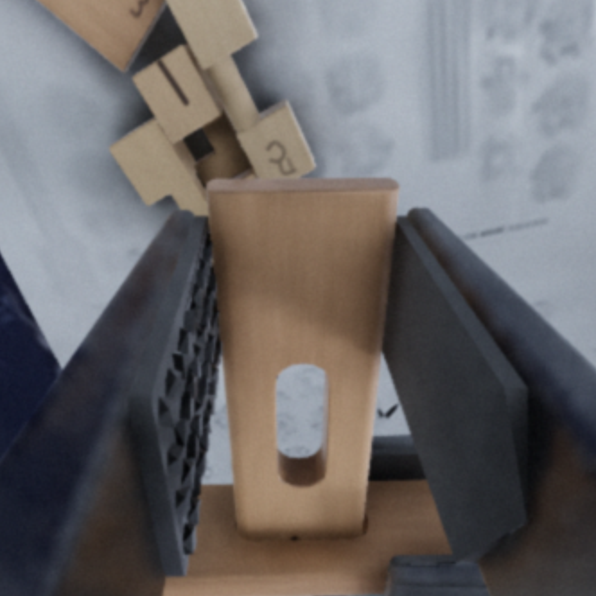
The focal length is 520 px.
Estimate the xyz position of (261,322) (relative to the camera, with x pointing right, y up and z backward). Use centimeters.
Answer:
(-0.6, -0.6, -8.7)

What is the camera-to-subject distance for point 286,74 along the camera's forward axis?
7.74 inches

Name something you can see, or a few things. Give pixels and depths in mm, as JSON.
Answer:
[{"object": "light wooden slotted block", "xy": [297, 254], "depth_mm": 83}]

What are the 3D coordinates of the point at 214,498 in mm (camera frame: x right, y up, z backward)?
(-20, -51, -121)

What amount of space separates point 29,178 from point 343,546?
0.589 feet

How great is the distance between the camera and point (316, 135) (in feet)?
0.67

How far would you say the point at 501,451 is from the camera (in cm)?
4.5

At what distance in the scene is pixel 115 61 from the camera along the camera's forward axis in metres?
0.18

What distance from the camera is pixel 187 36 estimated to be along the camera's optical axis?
0.17 m

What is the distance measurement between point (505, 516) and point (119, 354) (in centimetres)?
3.8

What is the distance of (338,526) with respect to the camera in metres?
0.11

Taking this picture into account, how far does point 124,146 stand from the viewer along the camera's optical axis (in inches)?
7.28

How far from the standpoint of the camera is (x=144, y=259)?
6.7 centimetres
